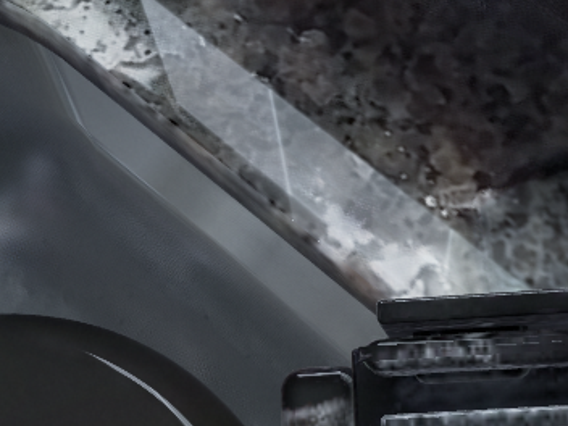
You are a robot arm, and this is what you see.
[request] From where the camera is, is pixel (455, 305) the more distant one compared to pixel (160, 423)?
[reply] No.
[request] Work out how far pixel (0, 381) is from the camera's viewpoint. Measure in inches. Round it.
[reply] 13 inches.
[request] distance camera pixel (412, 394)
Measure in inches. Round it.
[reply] 4 inches.
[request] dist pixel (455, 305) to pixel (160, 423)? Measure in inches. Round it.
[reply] 9 inches.
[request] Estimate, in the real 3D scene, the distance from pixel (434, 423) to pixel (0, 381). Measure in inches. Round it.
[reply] 10 inches.
